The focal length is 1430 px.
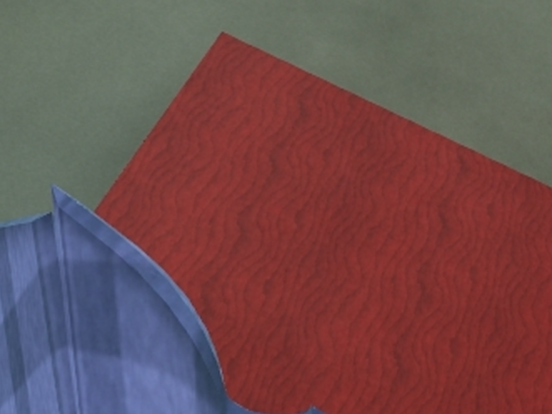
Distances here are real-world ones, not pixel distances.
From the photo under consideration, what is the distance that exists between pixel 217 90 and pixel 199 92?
0.042ft

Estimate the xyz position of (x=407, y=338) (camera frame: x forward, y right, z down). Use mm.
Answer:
(777, 72, 71)

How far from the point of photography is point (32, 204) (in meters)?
0.869

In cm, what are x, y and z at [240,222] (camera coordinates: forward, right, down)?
(80.2, -1.9, 0.9)

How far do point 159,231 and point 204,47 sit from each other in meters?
0.289

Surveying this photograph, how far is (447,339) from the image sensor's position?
78.5cm

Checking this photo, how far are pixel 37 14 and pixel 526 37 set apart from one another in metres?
0.419

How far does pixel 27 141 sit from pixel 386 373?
0.964ft

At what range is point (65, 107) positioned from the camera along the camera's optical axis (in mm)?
942

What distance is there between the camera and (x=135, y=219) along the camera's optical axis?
77.8 cm

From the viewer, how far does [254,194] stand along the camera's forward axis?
32.39 inches

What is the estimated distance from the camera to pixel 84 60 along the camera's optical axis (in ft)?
3.222

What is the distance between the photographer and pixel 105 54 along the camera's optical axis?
995mm

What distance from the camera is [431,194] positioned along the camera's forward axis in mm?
873

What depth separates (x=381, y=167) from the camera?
87.7cm

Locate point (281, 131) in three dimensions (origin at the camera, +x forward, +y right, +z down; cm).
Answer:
(87.2, 0.3, -4.6)

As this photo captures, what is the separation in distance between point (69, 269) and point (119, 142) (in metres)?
0.718
